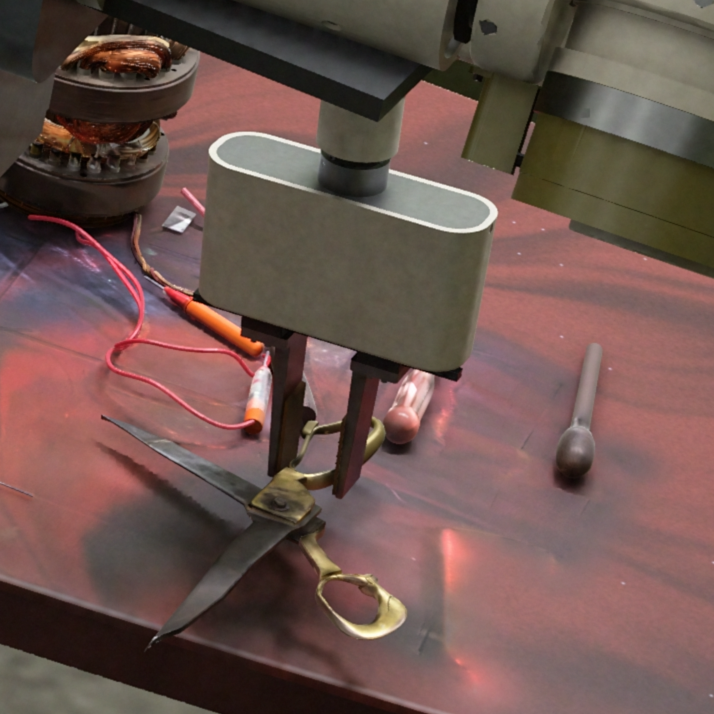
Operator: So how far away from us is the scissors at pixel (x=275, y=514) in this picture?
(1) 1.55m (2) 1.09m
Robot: (1) 1.55m
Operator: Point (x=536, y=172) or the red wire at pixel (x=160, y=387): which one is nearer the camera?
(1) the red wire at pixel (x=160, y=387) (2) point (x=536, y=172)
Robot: (2) point (x=536, y=172)
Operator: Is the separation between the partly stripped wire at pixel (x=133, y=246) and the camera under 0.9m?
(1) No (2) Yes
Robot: (1) No
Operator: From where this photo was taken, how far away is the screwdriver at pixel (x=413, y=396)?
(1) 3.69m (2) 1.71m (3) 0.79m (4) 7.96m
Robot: (2) 1.71m
